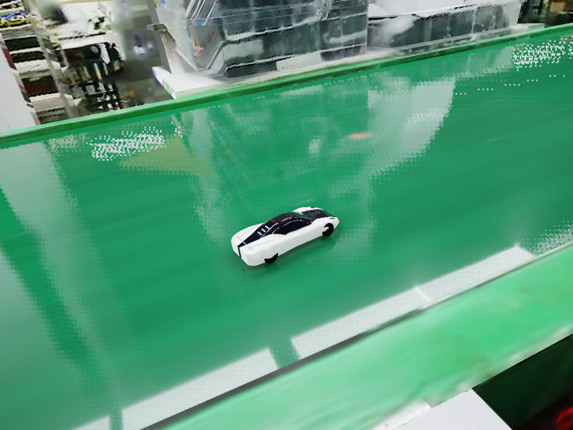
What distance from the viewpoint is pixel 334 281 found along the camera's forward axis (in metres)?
0.214

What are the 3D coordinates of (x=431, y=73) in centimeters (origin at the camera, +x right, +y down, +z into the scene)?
(26.6, -25.9, 68.3)

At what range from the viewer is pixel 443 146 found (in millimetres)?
372

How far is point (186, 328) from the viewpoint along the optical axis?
194mm

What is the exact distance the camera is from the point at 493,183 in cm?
29.3

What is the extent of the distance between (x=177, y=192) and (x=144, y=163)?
0.107 meters

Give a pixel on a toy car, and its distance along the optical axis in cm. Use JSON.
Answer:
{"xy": [286, 224], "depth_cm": 24.0}

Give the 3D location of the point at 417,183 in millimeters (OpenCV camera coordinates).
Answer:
(108, -26, 308)

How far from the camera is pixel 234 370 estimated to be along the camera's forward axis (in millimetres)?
168

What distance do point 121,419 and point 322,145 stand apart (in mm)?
325

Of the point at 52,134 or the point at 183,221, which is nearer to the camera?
the point at 183,221

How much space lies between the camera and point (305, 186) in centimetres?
32.8

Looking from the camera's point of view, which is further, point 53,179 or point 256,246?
point 53,179

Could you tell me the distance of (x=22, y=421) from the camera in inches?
6.22

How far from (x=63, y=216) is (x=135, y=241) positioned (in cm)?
10.1

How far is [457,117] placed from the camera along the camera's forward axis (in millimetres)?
445

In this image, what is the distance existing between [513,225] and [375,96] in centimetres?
39.2

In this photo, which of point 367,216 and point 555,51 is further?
point 555,51
